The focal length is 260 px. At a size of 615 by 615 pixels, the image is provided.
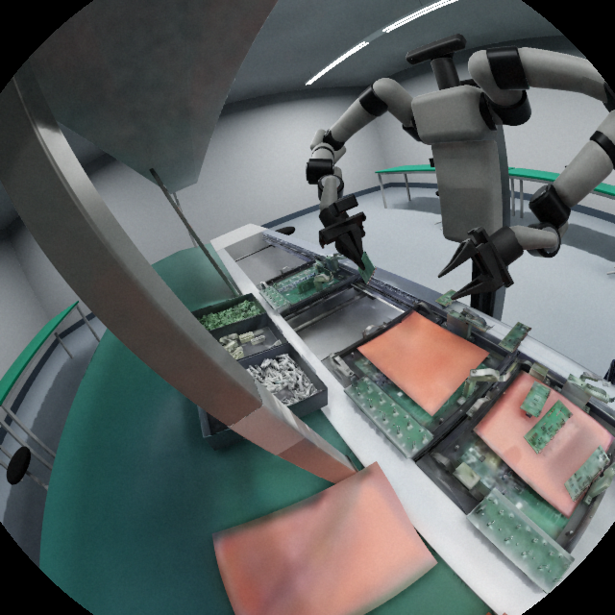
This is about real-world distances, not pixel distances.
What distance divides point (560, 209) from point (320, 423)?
530mm

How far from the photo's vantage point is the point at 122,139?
0.980 ft

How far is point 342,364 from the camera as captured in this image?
48.8 centimetres

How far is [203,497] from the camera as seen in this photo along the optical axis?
0.903 feet

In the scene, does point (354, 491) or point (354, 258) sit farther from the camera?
point (354, 258)

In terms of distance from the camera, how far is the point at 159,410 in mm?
430

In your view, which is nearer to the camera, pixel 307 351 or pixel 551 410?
pixel 551 410

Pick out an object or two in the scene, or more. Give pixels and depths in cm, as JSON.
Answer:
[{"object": "green strip board", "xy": [501, 525], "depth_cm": 15.6}, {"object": "orange-pink sheet", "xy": [416, 361], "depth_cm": 44.1}]

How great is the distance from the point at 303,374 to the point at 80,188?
1.441 ft

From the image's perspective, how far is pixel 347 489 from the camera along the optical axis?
27.7 cm

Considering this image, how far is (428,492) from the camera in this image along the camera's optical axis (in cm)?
24.5

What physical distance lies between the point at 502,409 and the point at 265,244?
1772mm

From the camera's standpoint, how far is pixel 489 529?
0.16 m

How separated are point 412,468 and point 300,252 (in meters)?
1.09

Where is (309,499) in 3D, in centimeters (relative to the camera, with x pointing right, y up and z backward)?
(0.3, -24.8, -27.0)

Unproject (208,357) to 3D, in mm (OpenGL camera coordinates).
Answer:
(-55, -28, -134)

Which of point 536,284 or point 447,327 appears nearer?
point 447,327

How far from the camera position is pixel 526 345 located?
369 mm
